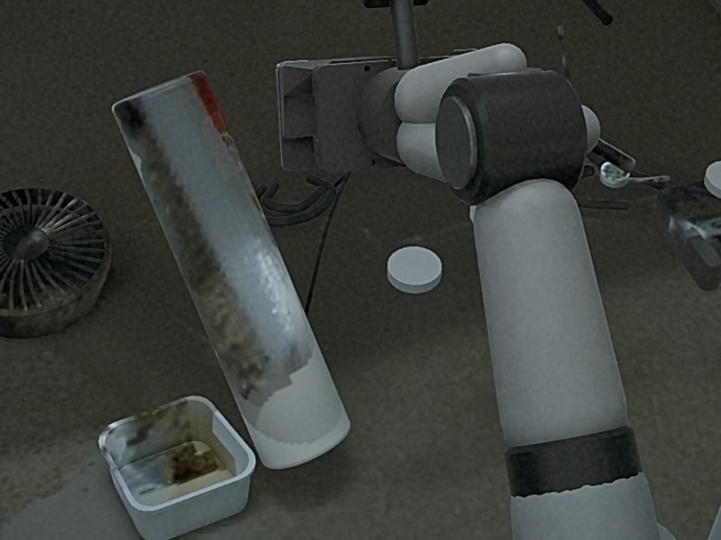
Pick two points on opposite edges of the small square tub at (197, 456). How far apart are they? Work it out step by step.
Actual size ≈ 14.5 cm
Edges: (116, 490), (244, 441)
Apparent size = √((244 − 116)² + (490 − 441)²) = 137 px
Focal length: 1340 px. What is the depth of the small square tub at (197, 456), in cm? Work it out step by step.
Depth = focal length × actual size ÷ apparent size = 1340 × 14.5 ÷ 137 = 141.8 cm
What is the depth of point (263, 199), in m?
1.894
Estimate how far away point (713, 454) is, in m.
1.623
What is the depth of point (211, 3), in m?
2.311
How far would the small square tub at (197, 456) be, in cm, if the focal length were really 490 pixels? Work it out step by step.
Depth = focal length × actual size ÷ apparent size = 490 × 14.5 ÷ 137 = 51.9 cm
